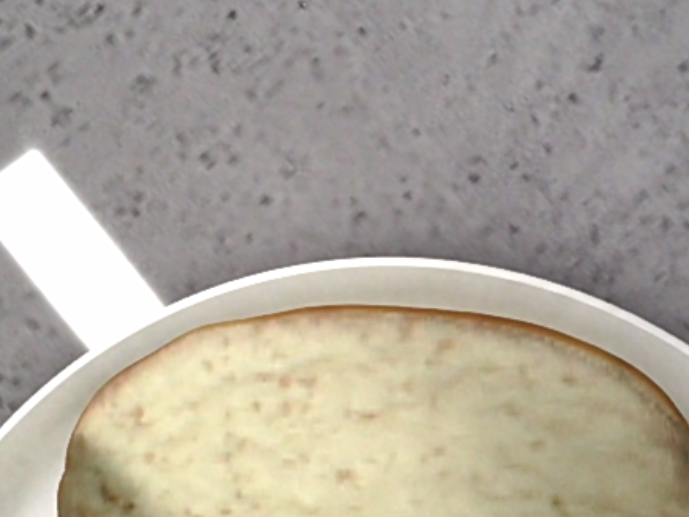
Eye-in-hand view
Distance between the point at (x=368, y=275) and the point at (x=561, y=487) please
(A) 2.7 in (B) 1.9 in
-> B
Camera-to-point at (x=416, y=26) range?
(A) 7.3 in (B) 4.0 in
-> A
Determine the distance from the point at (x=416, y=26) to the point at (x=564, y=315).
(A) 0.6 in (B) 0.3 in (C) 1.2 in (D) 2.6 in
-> D
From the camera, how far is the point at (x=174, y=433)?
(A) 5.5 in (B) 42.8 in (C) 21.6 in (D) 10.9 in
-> A
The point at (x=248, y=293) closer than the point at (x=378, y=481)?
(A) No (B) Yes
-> A
